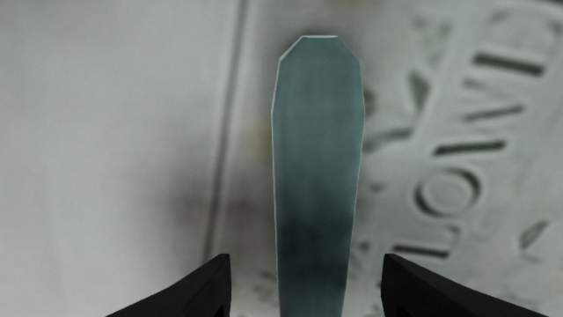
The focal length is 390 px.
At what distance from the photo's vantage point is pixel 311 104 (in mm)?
87

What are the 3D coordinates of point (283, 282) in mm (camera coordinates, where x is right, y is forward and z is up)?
(1, 108, -34)

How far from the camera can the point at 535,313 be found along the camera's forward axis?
0.206 ft

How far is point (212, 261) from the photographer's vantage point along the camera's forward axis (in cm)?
9.9

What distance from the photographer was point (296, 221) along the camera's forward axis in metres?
0.099

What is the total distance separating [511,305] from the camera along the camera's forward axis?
6.7 centimetres

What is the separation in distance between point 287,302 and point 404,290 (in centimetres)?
3.4

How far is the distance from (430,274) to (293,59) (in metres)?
0.056

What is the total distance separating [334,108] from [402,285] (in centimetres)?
4.5

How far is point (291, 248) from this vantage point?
0.103 metres

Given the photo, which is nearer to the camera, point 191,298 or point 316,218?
point 191,298

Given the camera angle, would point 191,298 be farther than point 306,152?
No

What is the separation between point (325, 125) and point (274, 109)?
12mm

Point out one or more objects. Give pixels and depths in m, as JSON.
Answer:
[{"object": "grey blue scrubbing brush", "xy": [325, 152], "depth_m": 0.092}]

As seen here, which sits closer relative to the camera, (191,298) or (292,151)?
(191,298)

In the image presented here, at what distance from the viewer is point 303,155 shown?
0.301ft

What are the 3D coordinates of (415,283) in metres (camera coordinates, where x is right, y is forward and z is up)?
(0.029, 0.086, -0.027)

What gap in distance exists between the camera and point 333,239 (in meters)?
0.102
